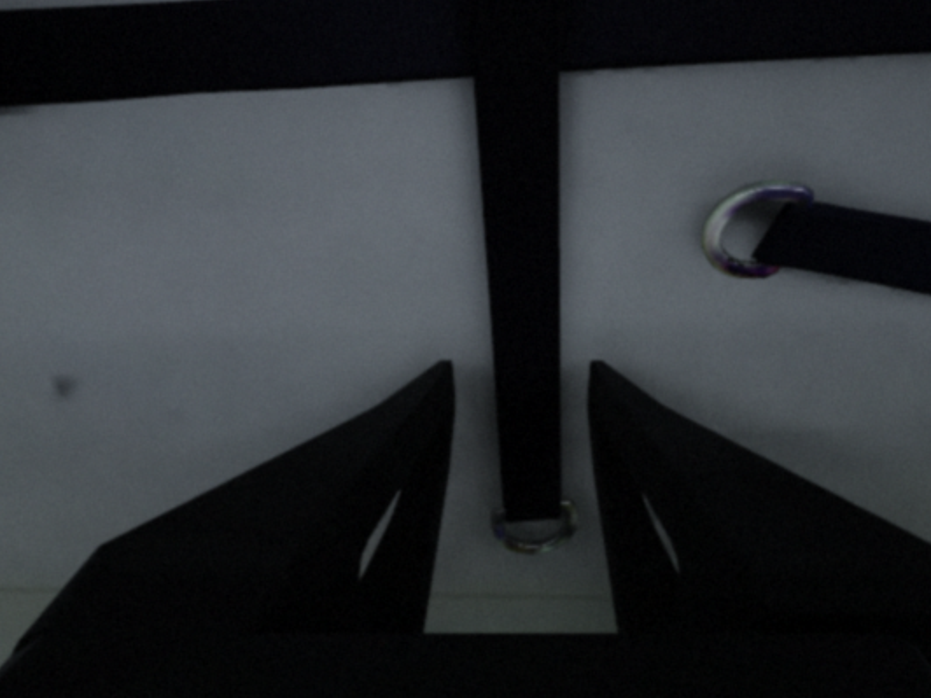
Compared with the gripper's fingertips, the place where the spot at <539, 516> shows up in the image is lower.
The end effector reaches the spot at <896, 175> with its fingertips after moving 8.2 cm right, 4.8 cm up and 1.1 cm forward.
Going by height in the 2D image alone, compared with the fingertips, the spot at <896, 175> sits higher.
